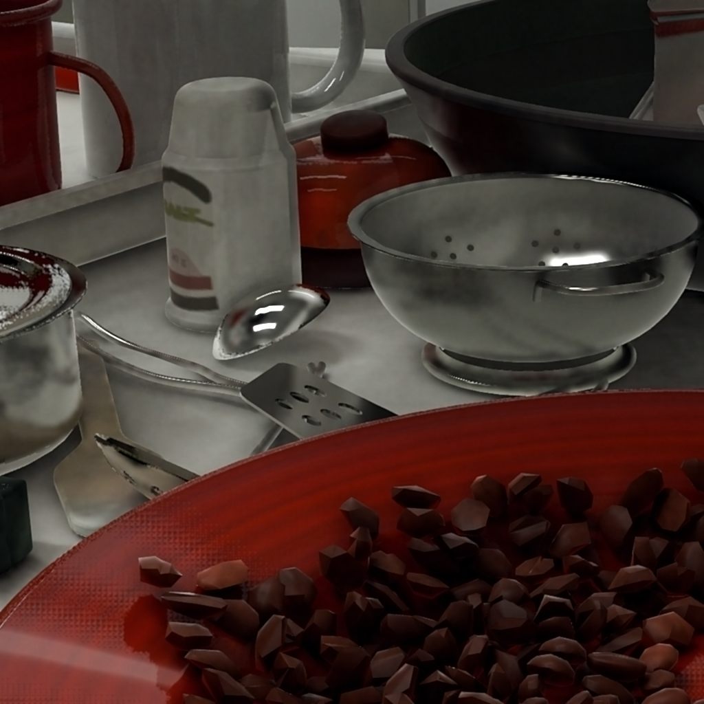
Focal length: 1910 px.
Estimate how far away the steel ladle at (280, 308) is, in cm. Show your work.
True size ≈ 3.3 cm
Opposite edges: (213, 342), (319, 289)
Size in pixels = √((319 − 213)² + (342 − 289)²) = 119 px
Depth = focal length × true size ÷ size in pixels = 1910 × 3.3 ÷ 119 = 53.0 cm
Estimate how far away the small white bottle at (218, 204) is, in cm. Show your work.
True size ≈ 4.0 cm
Opposite edges: (164, 206), (298, 202)
Size in pixels = √((298 − 164)² + (206 − 202)²) = 134 px
Depth = focal length × true size ÷ size in pixels = 1910 × 4.0 ÷ 134 = 57.0 cm
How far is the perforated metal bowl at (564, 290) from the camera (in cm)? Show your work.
True size ≈ 8.2 cm
Opposite edges: (371, 283), (687, 283)
Size in pixels = 687 − 371 = 316 px
Depth = focal length × true size ÷ size in pixels = 1910 × 8.2 ÷ 316 = 49.6 cm
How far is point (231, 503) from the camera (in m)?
0.390
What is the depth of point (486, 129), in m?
0.586
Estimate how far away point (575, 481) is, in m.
0.396
